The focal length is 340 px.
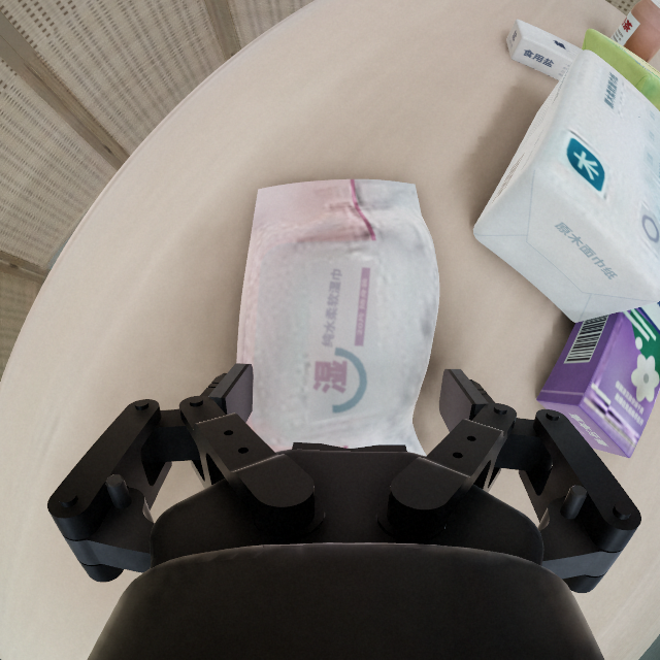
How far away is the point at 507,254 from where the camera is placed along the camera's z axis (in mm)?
172

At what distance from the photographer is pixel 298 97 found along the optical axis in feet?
0.648

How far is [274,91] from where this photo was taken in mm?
199

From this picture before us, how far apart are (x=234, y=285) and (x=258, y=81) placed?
15.9cm

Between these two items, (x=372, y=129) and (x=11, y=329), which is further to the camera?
(x=11, y=329)

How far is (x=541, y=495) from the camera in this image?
0.265 feet

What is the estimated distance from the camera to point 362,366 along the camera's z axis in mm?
146

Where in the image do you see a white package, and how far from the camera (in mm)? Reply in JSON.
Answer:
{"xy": [555, 61], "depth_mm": 181}

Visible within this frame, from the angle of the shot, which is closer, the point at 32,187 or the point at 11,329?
the point at 32,187

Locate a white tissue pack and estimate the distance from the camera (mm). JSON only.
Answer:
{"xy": [596, 237], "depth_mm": 111}

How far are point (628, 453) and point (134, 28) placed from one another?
114.0 cm

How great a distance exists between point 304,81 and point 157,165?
12.0 centimetres

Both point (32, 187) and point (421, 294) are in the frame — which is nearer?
point (421, 294)

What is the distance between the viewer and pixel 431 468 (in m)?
0.064

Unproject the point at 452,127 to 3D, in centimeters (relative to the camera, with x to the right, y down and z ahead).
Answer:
(8.3, -13.7, 19.2)

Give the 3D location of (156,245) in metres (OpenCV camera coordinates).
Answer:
(-0.107, -0.052, 0.187)

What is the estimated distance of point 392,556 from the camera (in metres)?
0.026

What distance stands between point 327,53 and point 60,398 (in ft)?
1.047

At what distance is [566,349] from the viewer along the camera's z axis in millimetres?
169
